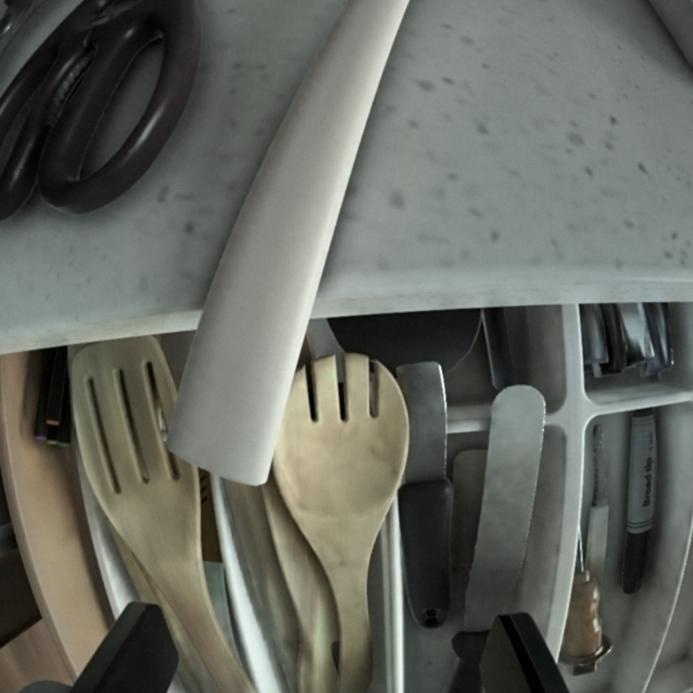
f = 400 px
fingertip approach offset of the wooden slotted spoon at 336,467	0.099 m
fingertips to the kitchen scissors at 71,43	Left: 0.084 m, up: 0.158 m, forward: 0.026 m
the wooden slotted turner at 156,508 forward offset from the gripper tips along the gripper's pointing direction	0.089 m
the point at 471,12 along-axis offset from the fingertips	0.029 m
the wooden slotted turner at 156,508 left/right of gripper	Left
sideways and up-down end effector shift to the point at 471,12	Right: 0.039 m, up: 0.155 m
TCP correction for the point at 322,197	Left: 0.000 m, up: 0.090 m
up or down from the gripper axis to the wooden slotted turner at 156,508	Down
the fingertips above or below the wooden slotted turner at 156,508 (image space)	Below
